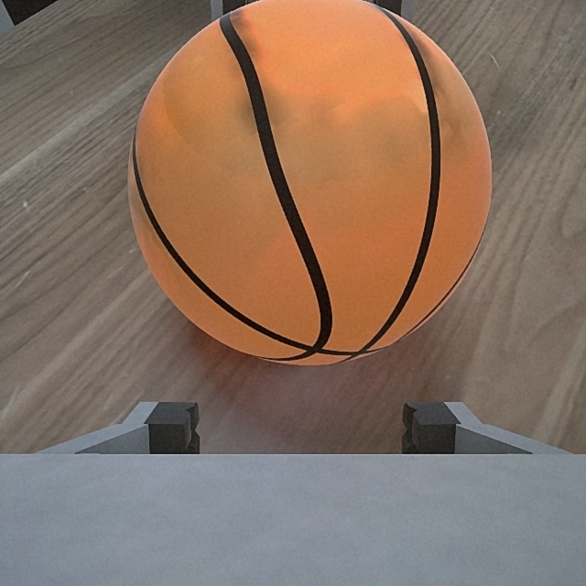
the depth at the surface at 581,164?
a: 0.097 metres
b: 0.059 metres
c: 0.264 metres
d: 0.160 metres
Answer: c
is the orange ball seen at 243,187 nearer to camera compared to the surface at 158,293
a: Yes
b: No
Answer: a
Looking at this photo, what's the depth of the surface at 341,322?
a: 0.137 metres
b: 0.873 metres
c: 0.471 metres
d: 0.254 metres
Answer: a
